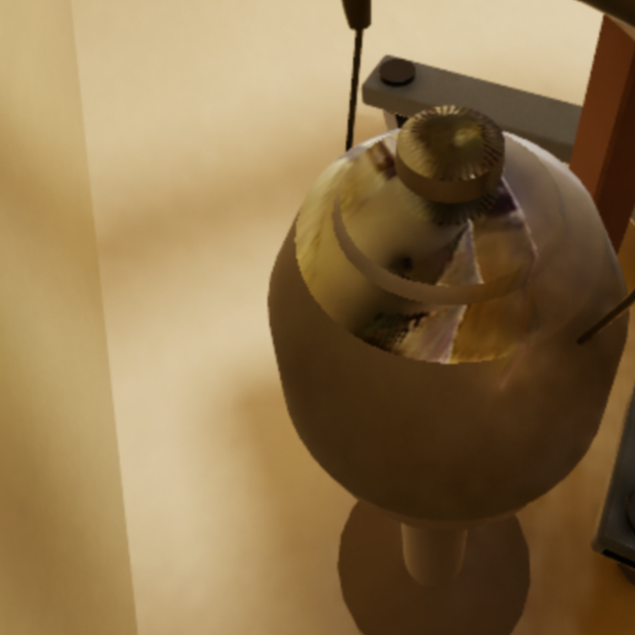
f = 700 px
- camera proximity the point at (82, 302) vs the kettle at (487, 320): the kettle at (487, 320)
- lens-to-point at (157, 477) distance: 0.886 m
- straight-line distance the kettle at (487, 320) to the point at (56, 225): 0.749 m
